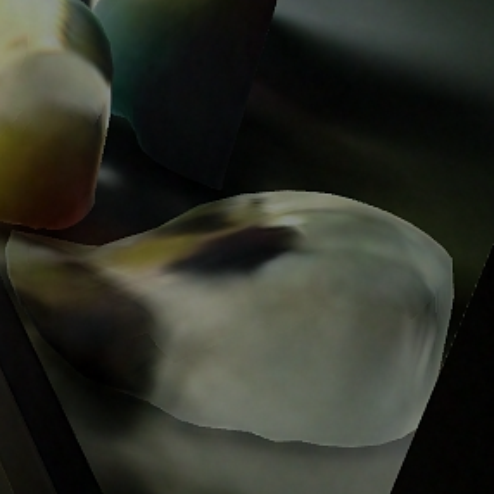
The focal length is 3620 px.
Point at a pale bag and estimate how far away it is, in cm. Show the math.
Position in the image: (244, 330)
Endpoints: (15, 294), (446, 329)
Span in pixels = √((446 - 15)² + (329 - 294)²) = 432 px
Actual span ≈ 18.5 cm
Depth = focal length · actual span / span in pixels = 3620 · 18.5 / 432 = 155.0 cm
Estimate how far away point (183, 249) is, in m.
1.561
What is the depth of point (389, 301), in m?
1.510
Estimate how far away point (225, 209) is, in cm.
159.9
